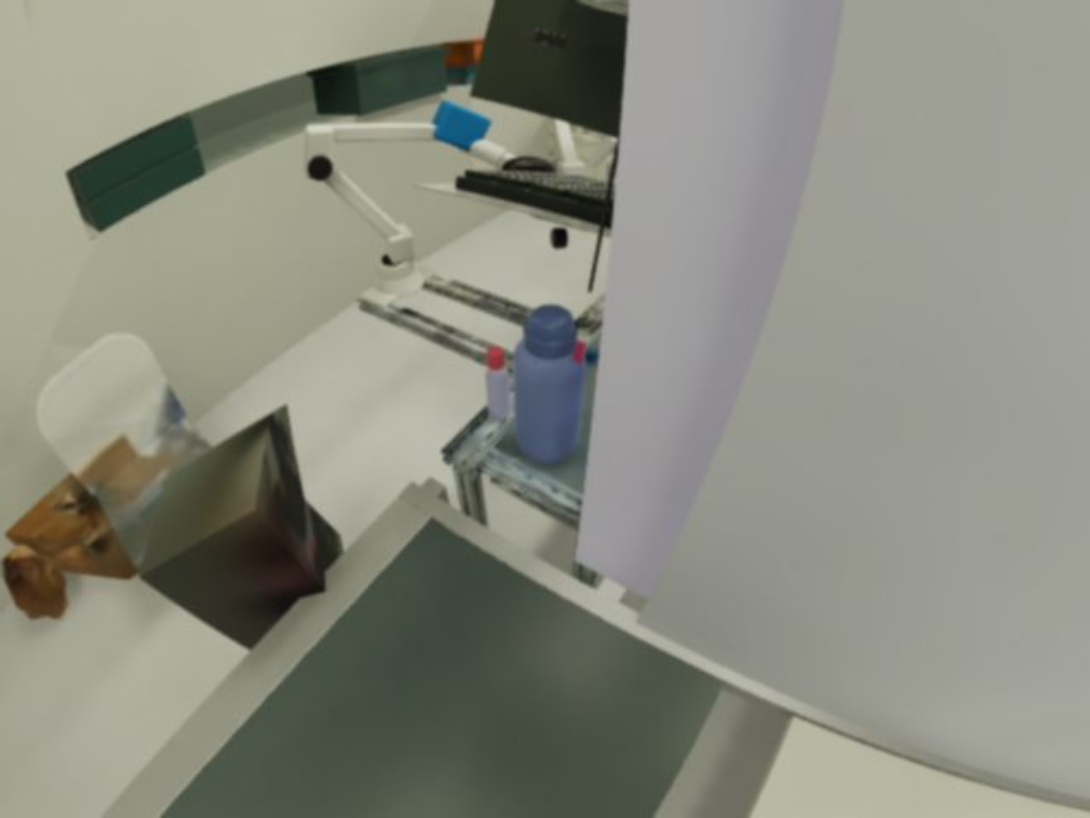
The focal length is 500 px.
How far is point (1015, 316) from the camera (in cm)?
15.1
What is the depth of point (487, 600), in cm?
55.2
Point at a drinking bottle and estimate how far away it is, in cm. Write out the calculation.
Position in the image: (544, 385)
Edges: (513, 383), (584, 383)
Size in pixels = 584 - 513 = 71 px
Physical size ≈ 8.7 cm
Distance = focal length · physical size / size in pixels = 500 · 8.7 / 71 = 61.3 cm
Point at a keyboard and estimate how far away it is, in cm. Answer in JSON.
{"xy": [513, 186], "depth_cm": 41.5}
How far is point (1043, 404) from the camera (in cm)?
15.9
